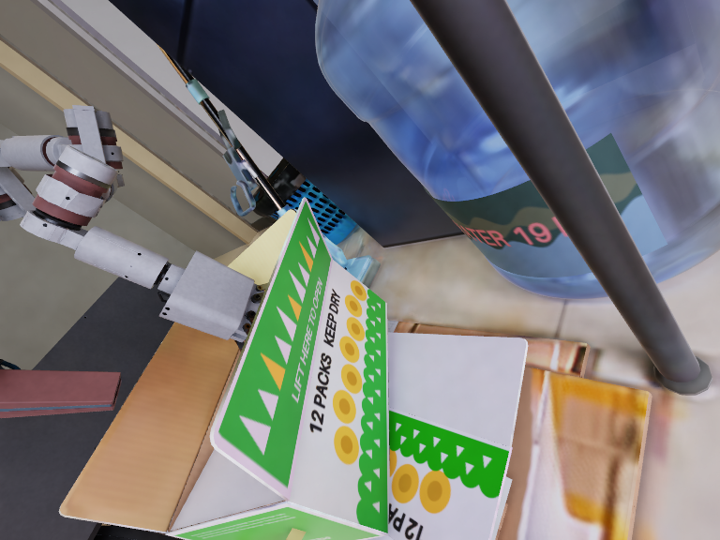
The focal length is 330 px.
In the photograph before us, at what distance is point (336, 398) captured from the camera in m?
0.340

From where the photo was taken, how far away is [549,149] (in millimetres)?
141

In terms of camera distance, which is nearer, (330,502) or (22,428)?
(330,502)

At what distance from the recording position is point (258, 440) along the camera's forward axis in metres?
0.229

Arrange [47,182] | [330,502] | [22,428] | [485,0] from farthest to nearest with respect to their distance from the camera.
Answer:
1. [22,428]
2. [47,182]
3. [330,502]
4. [485,0]

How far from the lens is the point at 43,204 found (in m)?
0.320

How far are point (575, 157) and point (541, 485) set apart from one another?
0.890 feet

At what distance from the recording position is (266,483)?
0.229 metres

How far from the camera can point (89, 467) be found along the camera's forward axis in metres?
0.357

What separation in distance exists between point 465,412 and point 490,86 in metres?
0.294

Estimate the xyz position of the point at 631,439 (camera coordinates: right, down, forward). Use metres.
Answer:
(0.209, 0.130, 0.255)

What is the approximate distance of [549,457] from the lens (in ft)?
0.934

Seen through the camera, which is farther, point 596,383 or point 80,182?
point 80,182

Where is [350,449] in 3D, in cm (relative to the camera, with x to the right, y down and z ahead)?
(-0.9, 17.3, 32.0)

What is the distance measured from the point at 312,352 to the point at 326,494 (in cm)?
12.4

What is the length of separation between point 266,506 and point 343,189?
1.720 ft

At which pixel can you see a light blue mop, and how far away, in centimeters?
(238, 165), 70.9 centimeters

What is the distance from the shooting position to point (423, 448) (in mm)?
333
